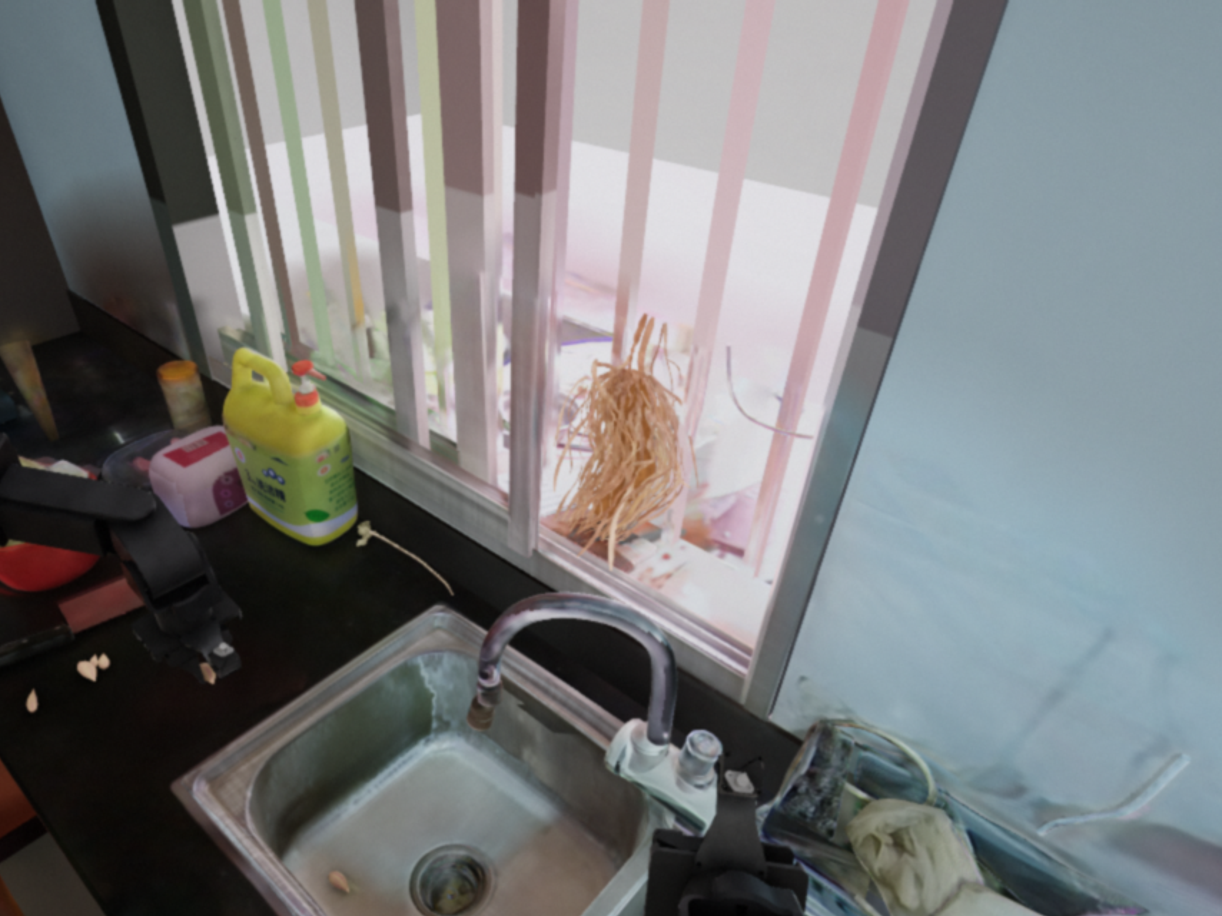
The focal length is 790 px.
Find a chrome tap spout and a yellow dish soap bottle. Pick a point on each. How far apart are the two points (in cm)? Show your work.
Chrome tap spout: at (641, 624), depth ≈ 72.7 cm
Yellow dish soap bottle: at (302, 468), depth ≈ 112.1 cm
Difference in the image plane ≈ 45.4 cm
Depth difference = 112.1 − 72.7 = 39.4 cm
Total distance = √(difference in the image plane² + depth difference²) = √(45.4² + 39.4²) = 60.1 cm
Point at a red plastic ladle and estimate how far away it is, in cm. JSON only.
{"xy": [29, 561], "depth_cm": 109.1}
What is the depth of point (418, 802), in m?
1.115
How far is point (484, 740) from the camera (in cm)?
116.6
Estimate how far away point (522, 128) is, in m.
0.710
